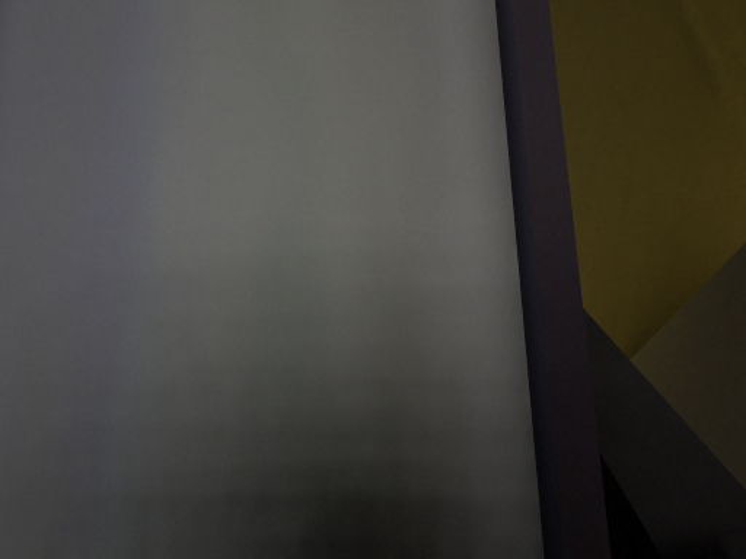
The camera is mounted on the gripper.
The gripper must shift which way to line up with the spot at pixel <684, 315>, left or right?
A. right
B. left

A. right

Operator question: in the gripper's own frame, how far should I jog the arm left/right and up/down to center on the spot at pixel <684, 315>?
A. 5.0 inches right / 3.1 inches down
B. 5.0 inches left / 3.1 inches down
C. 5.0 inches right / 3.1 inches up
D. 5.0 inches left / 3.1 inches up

A. 5.0 inches right / 3.1 inches down

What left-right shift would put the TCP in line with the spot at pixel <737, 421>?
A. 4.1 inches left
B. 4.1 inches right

B. 4.1 inches right

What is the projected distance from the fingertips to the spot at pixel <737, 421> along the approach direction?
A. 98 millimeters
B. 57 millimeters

A. 98 millimeters

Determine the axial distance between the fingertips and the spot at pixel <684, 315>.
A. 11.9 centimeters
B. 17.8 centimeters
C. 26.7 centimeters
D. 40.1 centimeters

B. 17.8 centimeters

